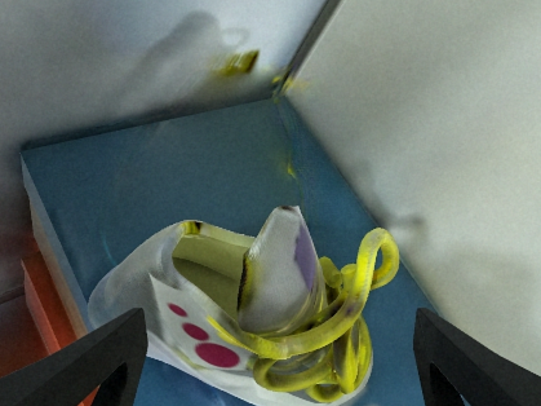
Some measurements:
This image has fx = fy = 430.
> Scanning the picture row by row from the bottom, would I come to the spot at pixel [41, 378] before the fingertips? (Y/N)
Y
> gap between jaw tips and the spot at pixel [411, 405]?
approximately 208 millimeters
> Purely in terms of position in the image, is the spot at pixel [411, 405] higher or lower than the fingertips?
lower
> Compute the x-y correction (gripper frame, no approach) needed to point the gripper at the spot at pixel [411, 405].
right: 79 millimeters / down: 157 millimeters
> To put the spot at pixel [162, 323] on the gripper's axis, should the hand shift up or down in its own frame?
down
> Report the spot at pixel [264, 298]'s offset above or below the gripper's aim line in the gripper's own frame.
down: 14 millimeters
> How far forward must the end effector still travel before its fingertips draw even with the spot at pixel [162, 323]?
approximately 55 millimeters
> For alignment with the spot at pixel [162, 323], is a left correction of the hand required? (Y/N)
Y
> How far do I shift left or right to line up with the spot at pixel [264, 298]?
left: 7 millimeters
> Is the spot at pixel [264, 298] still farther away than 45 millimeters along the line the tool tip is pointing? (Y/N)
N
